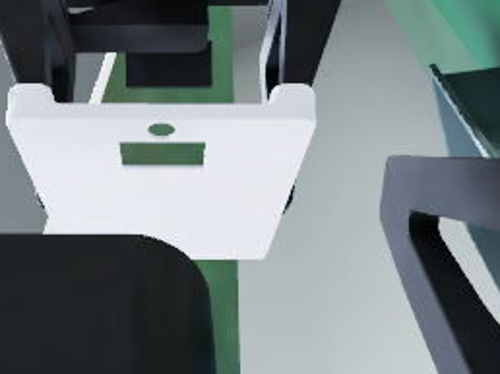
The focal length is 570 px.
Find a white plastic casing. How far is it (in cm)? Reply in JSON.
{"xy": [266, 152], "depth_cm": 13.4}
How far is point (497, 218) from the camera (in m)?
0.080
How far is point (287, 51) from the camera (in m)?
0.167
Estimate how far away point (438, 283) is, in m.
0.099
